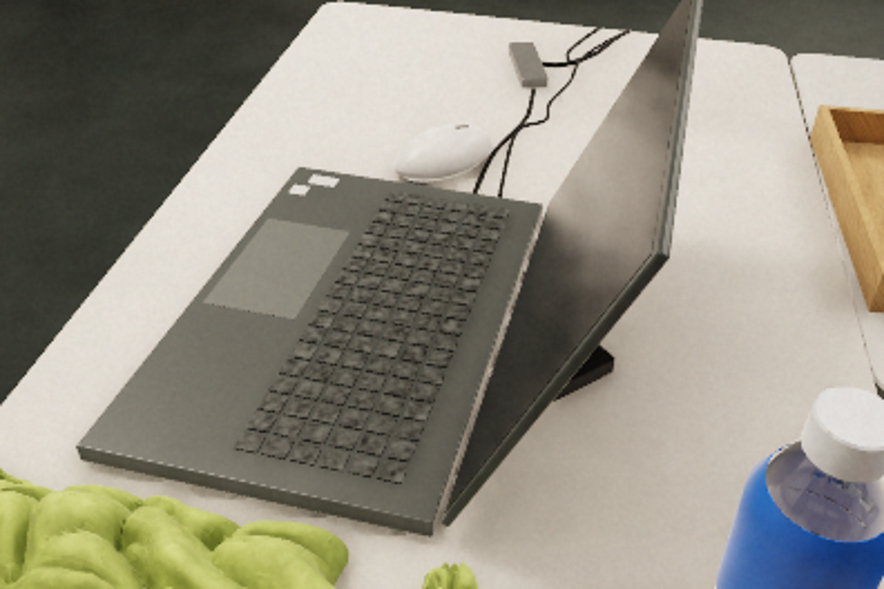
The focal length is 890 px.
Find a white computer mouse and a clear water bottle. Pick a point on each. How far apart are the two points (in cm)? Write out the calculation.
White computer mouse: pixel (418, 155), depth: about 82.4 cm
Clear water bottle: pixel (811, 491), depth: about 33.6 cm
Difference in the image plane: about 26.7 cm
Depth difference = 82.4 - 33.6 = 48.8 cm
Total distance = sqrt(difference in the image plane^2 + depth difference^2) = sqrt(26.7^2 + 48.8^2) = 55.6 cm
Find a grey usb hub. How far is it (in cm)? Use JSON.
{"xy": [525, 59], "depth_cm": 103.1}
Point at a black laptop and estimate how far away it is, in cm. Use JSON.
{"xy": [387, 340], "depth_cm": 64.0}
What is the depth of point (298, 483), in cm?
53.7
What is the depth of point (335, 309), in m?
0.66
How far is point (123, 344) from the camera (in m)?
0.65
